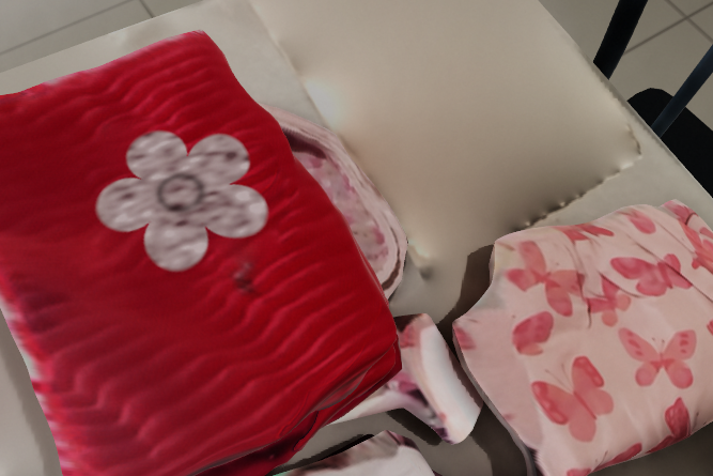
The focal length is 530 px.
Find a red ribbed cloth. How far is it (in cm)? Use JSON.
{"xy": [177, 316], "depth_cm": 27.9}
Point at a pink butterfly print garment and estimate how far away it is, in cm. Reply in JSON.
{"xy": [555, 343], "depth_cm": 37.3}
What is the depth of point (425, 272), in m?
0.44
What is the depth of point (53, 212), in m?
0.30
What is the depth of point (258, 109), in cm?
35.2
